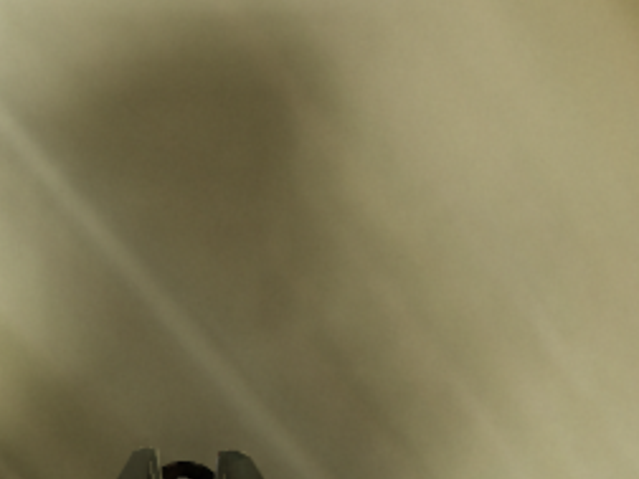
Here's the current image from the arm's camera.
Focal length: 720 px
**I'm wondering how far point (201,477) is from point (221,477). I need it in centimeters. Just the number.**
1.0

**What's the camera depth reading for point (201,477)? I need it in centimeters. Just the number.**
9.4

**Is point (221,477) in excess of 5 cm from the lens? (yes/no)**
yes

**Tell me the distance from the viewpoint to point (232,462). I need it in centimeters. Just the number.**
9.0

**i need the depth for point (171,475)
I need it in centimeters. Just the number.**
9.3

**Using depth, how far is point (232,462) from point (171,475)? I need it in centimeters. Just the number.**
1.0

